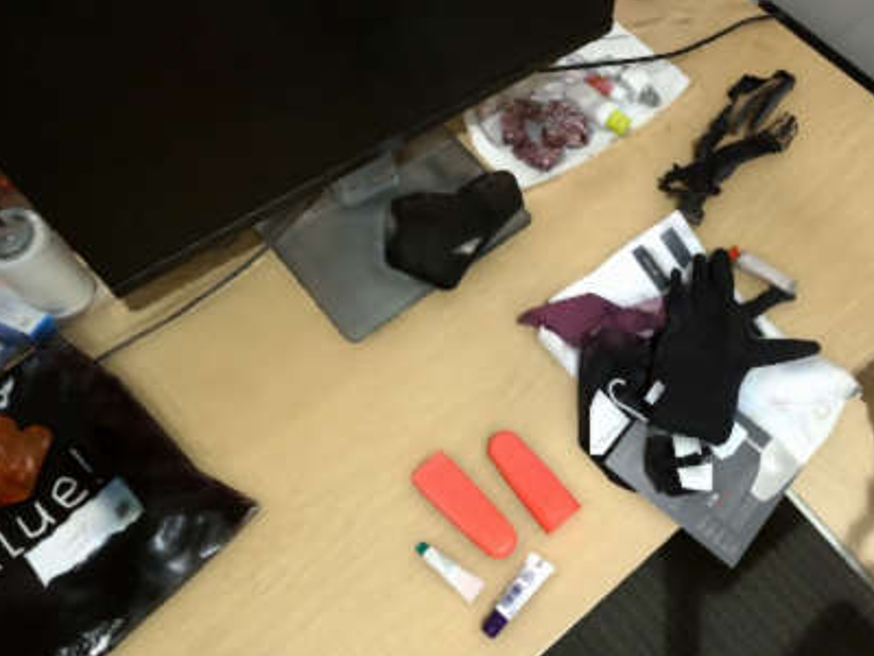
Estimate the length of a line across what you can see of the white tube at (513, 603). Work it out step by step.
Physical span ≈ 8.3 cm
Edges: (490, 638), (543, 560)
Apparent span = √((543 − 490)² + (638 − 560)²) = 94 px
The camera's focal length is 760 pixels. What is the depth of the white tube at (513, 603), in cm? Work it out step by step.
Distance from the camera = focal length × physical span / apparent span = 760 × 8.3 / 94 = 67.1 cm
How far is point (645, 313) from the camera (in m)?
0.801
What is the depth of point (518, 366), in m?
0.795
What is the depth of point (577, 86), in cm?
92.7
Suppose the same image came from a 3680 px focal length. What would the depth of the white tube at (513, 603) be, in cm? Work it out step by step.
Distance from the camera = focal length × physical span / apparent span = 3680 × 8.3 / 94 = 324.9 cm
